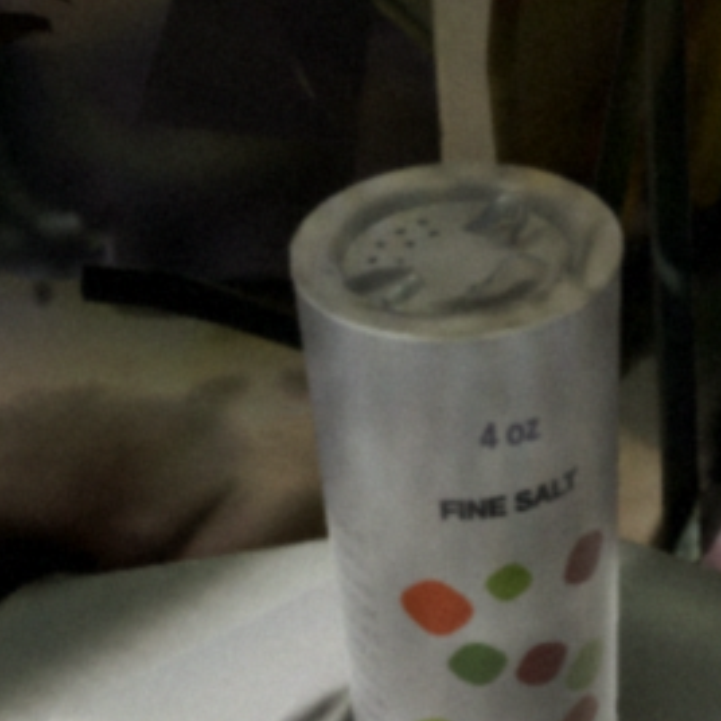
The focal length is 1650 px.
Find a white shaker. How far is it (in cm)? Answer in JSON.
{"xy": [421, 464], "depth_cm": 19.8}
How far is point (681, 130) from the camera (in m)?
1.414
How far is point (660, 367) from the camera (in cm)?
153.4
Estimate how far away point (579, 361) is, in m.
0.196
